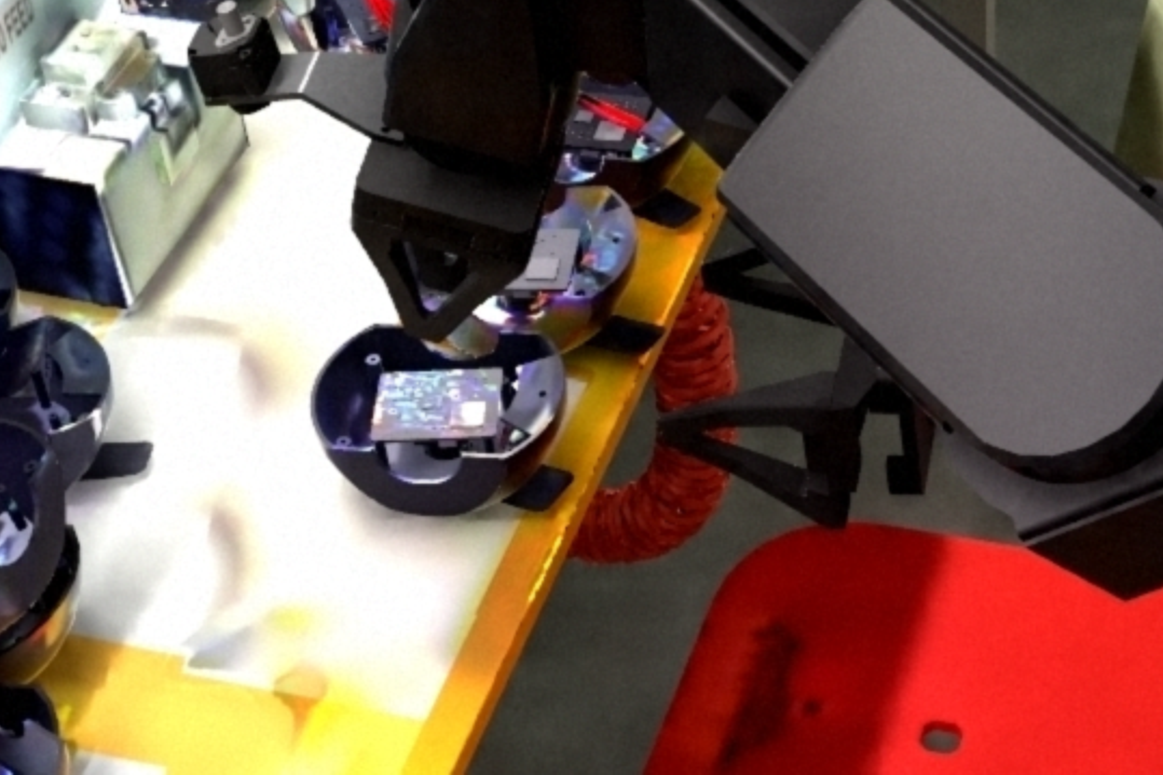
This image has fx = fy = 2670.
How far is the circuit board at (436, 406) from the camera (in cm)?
109.2
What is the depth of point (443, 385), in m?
1.09
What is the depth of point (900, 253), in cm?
74.3
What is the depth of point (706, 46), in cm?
85.2
